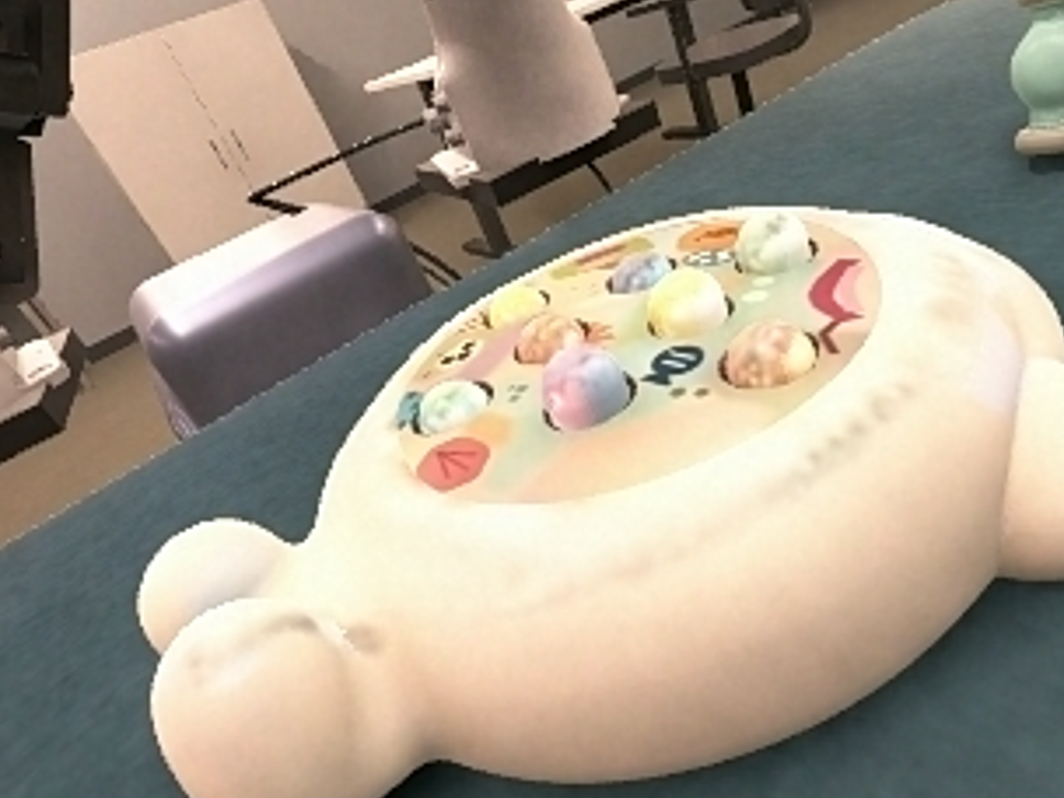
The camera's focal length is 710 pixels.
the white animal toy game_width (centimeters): 21.1
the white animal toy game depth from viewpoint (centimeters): 13.5
